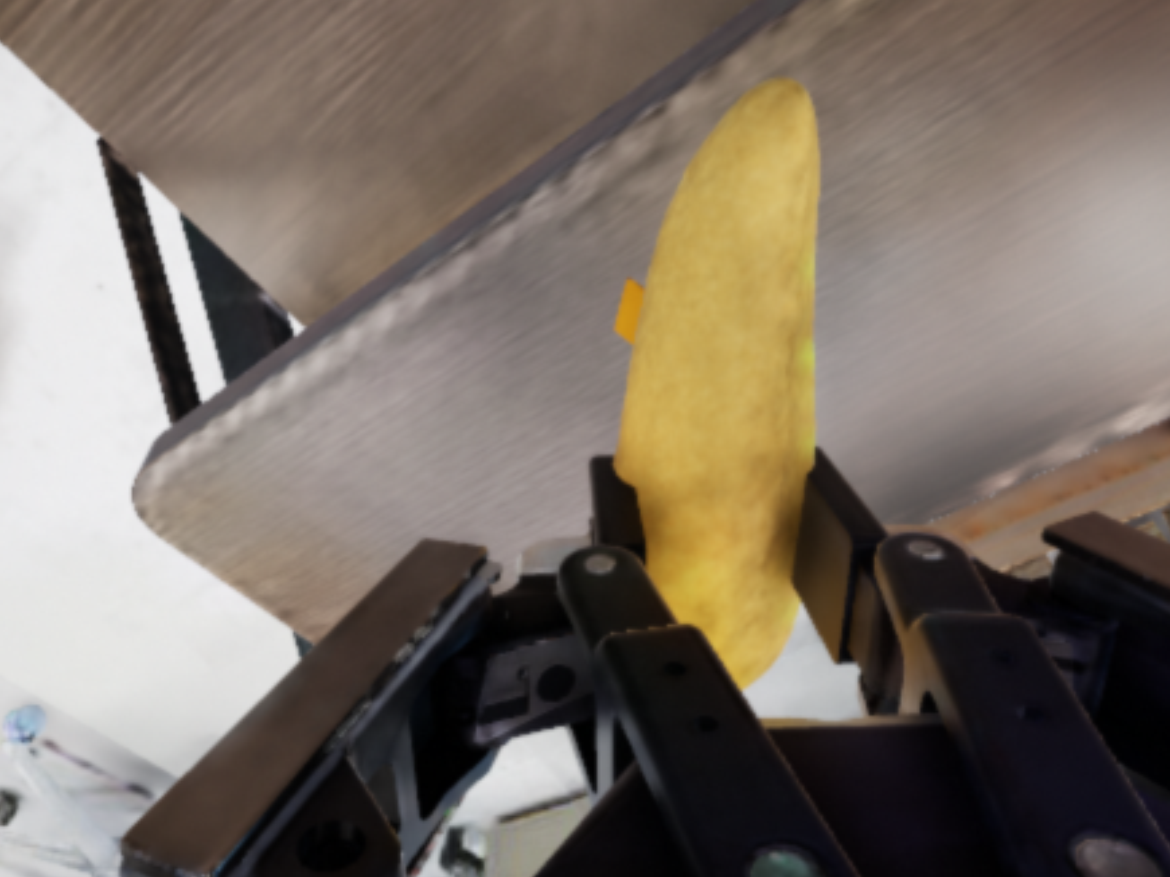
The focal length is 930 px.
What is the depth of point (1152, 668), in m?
0.120
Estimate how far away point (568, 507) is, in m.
0.249
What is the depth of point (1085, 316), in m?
0.208
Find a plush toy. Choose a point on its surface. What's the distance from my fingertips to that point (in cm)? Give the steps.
Where the fingertips would meet: at (701, 497), depth ~ 17.2 cm
Plush toy: at (724, 496), depth ~ 14.8 cm
Forward = object depth - fingertip depth = 14.8 - 17.2 = -2.4 cm
Right of the fingertips ~ -0.1 cm
Down from the fingertips ~ -0.1 cm
Straight-line distance = sqrt(forward**2 + right**2 + down**2) = sqrt((-2.4)**2 + (-0.1)**2 + (-0.1)**2) = 2.4 cm
